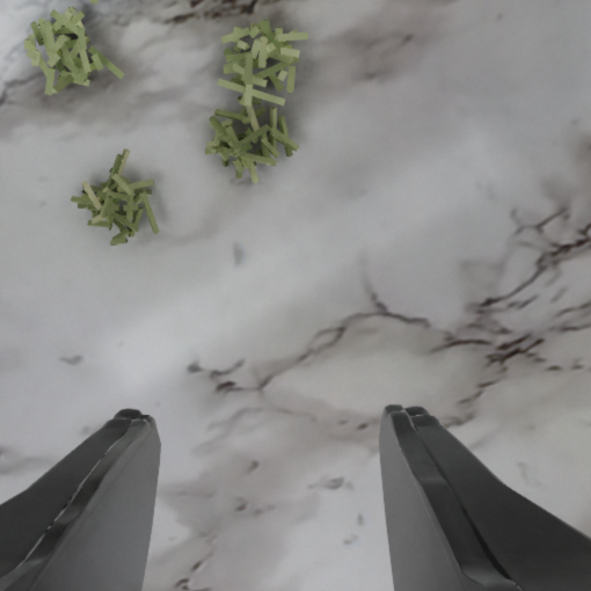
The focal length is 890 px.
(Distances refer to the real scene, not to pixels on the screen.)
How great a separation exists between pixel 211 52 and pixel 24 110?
4.9 centimetres

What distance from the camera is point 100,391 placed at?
0.812ft

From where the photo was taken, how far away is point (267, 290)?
233 mm

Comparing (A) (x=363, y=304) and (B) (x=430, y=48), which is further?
(A) (x=363, y=304)

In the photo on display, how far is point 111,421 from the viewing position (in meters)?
0.137

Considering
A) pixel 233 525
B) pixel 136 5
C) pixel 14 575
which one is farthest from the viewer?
pixel 233 525

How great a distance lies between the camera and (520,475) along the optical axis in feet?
0.835

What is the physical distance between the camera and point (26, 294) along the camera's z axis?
236mm

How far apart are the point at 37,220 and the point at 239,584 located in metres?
0.127

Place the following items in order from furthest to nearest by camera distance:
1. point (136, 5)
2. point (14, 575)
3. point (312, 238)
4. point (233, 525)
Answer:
point (233, 525)
point (312, 238)
point (136, 5)
point (14, 575)

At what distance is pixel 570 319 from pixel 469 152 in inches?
2.11

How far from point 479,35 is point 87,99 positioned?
0.095m

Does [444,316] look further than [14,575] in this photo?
Yes

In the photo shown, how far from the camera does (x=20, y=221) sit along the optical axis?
8.94 inches

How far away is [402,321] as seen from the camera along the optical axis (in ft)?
0.772

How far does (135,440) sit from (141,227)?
0.353 ft

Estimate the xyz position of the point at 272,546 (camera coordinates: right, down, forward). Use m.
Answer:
(-0.007, 0.074, 0.268)

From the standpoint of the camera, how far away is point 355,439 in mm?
251

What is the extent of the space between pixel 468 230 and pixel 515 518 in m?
0.133

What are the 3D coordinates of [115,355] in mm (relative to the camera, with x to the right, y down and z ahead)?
(-49, 16, 243)

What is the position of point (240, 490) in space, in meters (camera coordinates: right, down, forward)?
(-0.016, 0.056, 0.260)

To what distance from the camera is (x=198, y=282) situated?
0.763 feet

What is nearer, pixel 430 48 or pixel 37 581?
pixel 37 581
